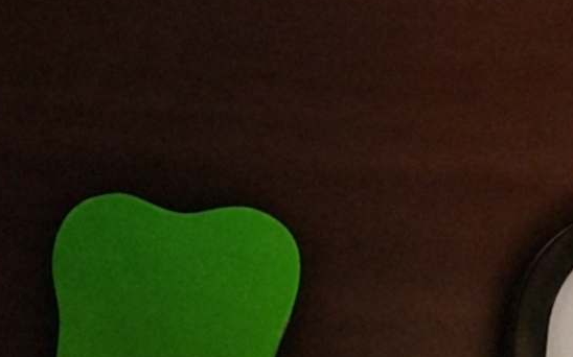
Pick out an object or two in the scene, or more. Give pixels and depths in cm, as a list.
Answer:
- whiteboard eraser (202, 283): 15.7 cm

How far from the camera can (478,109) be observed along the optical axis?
0.621 feet

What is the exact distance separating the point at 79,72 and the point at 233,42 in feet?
0.097

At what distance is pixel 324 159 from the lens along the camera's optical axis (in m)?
0.184

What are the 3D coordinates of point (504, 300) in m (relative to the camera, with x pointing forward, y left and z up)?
(0.179, -0.038, -0.021)

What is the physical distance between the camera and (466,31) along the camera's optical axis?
19.4 centimetres

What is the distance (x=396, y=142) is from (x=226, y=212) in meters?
0.041

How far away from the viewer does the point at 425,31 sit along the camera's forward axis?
7.60 inches

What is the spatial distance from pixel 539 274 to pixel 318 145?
0.044m

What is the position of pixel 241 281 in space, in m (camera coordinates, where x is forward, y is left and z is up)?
(0.158, 0.007, -0.016)

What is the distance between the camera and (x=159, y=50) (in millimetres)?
188

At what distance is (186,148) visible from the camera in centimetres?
18.2

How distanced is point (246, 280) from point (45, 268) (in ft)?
0.128

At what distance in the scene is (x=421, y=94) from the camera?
0.189 metres

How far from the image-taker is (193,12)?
19.1 cm
